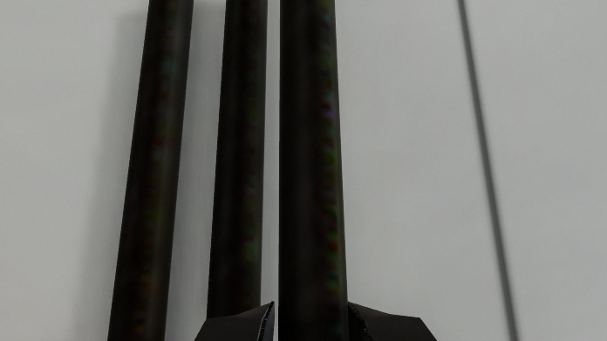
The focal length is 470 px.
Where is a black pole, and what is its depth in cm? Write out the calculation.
Pixel: (321, 228)
Opposite edges: (279, 193), (343, 193)
Size in pixels = 343 − 279 = 64 px
Actual size ≈ 1.7 cm
Distance = focal length × actual size / size in pixels = 470 × 1.7 / 64 = 12.5 cm
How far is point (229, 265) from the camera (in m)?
0.147
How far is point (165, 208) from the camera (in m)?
0.155
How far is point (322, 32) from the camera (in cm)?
14.0
